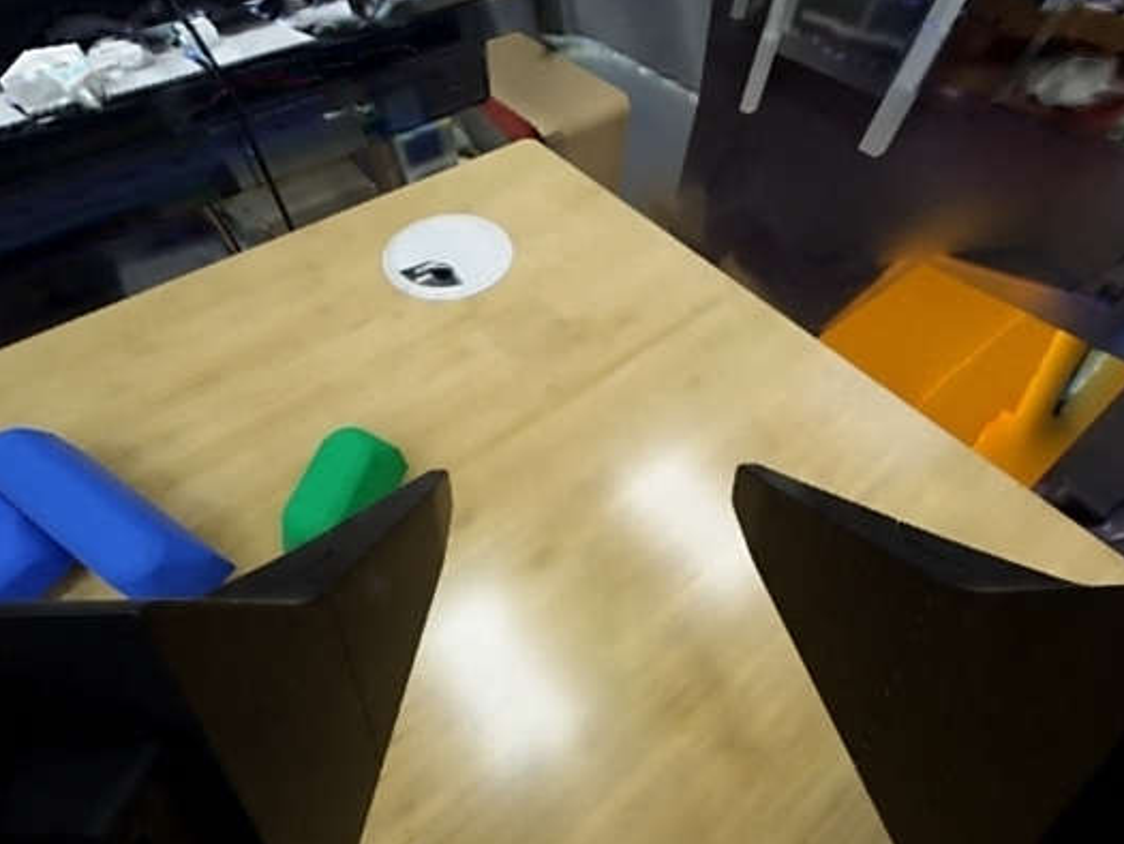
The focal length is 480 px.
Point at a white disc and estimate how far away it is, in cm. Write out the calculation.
Position in the image: (437, 238)
Edges: (385, 254), (509, 254)
Size in the image = 509 - 385 = 124 px
True size ~ 9.0 cm
Depth = focal length * true size / size in the image = 480 * 9.0 / 124 = 34.8 cm
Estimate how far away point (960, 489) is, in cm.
25.0
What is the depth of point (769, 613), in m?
0.219
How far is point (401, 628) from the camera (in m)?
0.081
